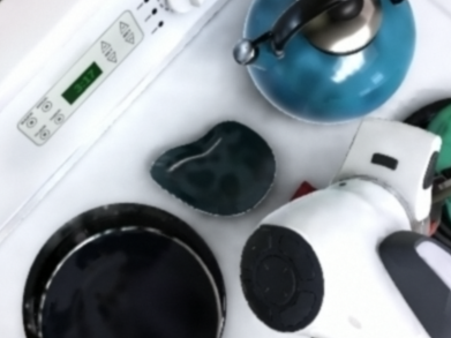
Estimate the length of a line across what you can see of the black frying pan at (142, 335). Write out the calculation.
Actual size ≈ 20.9 cm
Edge pixels: (38, 318), (221, 318)
Apparent size = 221 - 38 = 183 px
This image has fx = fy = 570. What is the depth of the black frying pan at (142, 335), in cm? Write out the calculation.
Depth = focal length * actual size / apparent size = 570 * 20.9 / 183 = 65.1 cm
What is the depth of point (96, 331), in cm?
67.7
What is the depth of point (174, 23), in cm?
58.0
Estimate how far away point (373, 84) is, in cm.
62.1
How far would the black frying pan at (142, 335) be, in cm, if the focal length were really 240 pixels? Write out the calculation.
Depth = focal length * actual size / apparent size = 240 * 20.9 / 183 = 27.4 cm
